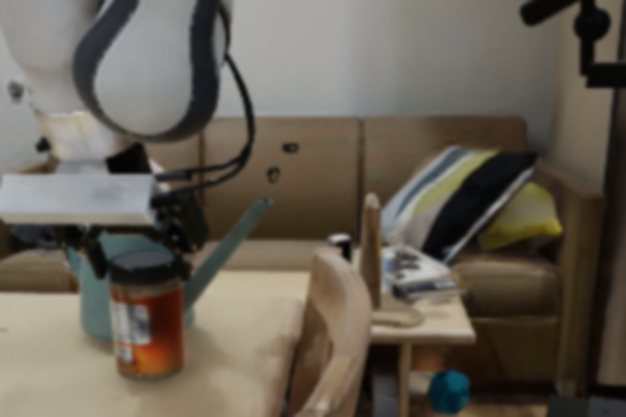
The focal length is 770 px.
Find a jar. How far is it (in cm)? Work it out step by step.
Position in the image: (160, 319)
Edge pixels: (145, 286), (151, 382)
Apparent size = √((151 - 145)² + (382 - 286)²) = 96 px
Actual size ≈ 10.5 cm
Distance = focal length × actual size / apparent size = 770 × 10.5 / 96 = 84.2 cm
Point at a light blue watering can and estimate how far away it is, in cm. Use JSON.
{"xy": [218, 261], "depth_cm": 85.3}
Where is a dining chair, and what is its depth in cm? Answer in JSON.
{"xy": [347, 349], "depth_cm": 60.7}
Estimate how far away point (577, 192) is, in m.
2.235
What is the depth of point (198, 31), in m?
0.494
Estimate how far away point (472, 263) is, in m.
2.392
